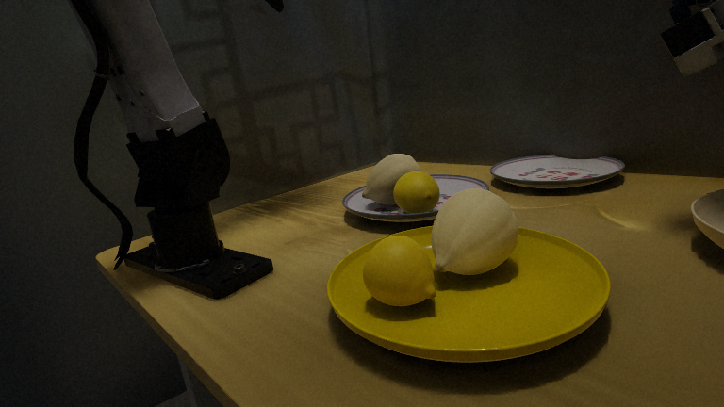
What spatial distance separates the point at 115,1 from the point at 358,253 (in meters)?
0.30

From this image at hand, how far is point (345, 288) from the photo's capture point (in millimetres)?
329

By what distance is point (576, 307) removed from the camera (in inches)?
10.69

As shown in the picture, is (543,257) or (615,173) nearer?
(543,257)

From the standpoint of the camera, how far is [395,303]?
0.29 metres

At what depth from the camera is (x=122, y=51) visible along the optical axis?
35.4 centimetres

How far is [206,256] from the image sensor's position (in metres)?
0.43

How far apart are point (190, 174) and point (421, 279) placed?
0.25 meters

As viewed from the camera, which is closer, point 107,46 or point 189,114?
point 107,46

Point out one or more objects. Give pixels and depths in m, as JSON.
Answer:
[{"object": "yellow lemon", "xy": [400, 256], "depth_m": 0.289}, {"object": "white fruit", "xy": [482, 230], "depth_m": 0.310}, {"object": "white printed plate", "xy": [564, 168], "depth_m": 0.646}]

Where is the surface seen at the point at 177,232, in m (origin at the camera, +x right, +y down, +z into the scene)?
(-0.184, 0.029, 0.407)

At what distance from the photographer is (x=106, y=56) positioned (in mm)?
346

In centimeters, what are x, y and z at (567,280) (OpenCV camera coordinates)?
(15.5, 5.8, 30.7)

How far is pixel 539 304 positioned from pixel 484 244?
2.23 inches

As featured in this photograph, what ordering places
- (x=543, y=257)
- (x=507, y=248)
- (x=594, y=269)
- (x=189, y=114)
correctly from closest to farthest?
1. (x=594, y=269)
2. (x=507, y=248)
3. (x=543, y=257)
4. (x=189, y=114)

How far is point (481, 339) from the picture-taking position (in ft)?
0.85

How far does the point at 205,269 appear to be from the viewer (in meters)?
0.41

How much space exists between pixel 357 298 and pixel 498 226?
123 millimetres
